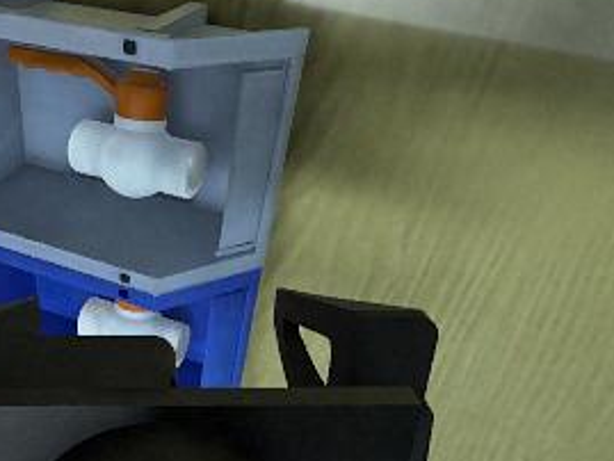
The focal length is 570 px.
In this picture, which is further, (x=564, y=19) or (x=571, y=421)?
(x=571, y=421)

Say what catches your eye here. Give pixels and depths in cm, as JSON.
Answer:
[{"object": "white ball valve", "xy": [133, 151], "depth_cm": 27.9}]

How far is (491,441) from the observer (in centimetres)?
37.4

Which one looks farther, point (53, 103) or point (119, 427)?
point (53, 103)

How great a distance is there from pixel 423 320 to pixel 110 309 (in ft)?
0.85

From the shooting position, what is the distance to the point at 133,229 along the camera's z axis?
0.985 feet

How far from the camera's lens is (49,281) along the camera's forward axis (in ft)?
1.27

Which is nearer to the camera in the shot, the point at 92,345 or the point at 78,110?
the point at 92,345

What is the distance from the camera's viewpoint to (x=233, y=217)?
0.28 meters

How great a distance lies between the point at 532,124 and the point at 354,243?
0.317 ft

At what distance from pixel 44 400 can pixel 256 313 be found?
0.27 m

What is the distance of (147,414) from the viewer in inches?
4.14

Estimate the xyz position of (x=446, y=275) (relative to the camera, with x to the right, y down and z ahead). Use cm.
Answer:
(6.6, 2.4, 32.7)

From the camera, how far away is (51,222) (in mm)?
290

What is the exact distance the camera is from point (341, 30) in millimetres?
279

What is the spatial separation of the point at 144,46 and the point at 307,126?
4.19 inches

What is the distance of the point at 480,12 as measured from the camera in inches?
10.54

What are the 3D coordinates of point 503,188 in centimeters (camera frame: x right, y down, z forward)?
(8.4, -1.8, 30.1)
